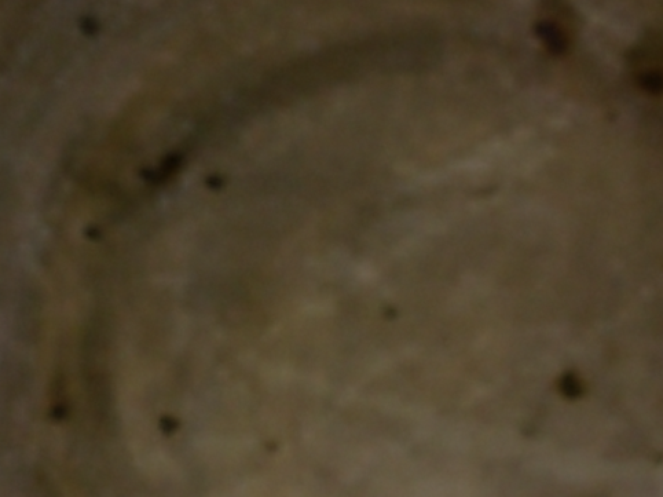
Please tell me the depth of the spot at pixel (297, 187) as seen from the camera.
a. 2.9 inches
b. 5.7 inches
b.

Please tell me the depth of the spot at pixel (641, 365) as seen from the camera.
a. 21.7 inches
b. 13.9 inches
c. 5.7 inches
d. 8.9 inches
c.

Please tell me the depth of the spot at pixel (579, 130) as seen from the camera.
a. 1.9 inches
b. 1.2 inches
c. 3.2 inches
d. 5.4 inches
d.

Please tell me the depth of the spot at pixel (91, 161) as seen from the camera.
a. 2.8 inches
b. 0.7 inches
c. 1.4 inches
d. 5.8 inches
d.

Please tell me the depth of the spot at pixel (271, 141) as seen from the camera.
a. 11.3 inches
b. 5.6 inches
b.

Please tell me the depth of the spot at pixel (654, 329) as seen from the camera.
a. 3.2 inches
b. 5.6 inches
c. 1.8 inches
b.

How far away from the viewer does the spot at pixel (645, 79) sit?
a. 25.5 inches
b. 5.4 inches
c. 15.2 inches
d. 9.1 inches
b.

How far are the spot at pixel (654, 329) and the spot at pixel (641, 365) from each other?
0.2 inches.

